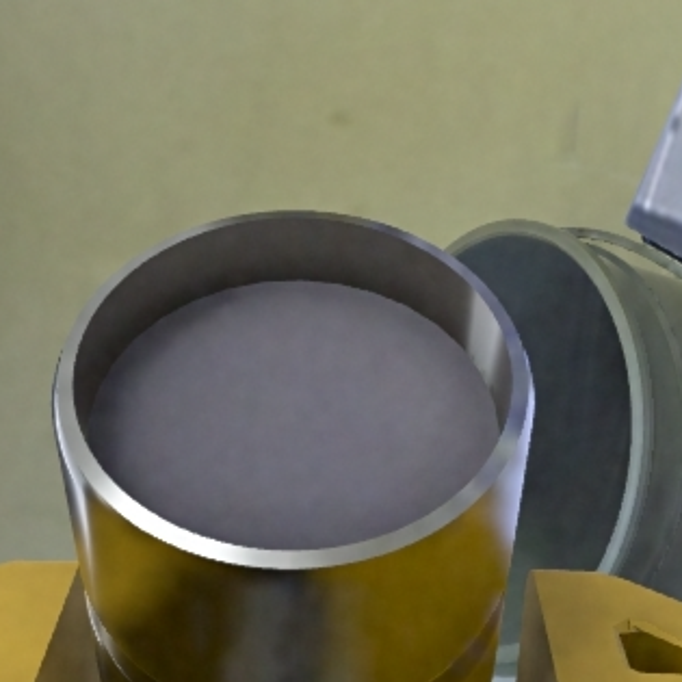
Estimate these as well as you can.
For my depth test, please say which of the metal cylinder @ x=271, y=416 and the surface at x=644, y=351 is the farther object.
Ranking the metal cylinder @ x=271, y=416 and the surface at x=644, y=351 by depth, the farther comes out as the surface at x=644, y=351.
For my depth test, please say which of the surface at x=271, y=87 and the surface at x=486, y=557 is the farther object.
Ranking the surface at x=271, y=87 and the surface at x=486, y=557 by depth, the farther comes out as the surface at x=271, y=87.
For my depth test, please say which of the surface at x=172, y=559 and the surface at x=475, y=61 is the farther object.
Ranking the surface at x=172, y=559 and the surface at x=475, y=61 by depth, the farther comes out as the surface at x=475, y=61.
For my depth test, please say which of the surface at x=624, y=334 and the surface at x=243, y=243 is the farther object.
Ranking the surface at x=624, y=334 and the surface at x=243, y=243 by depth, the farther comes out as the surface at x=624, y=334.
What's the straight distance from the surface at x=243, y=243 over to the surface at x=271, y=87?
Measured in 3D, the distance from the surface at x=243, y=243 to the surface at x=271, y=87 is 196.7 centimeters.
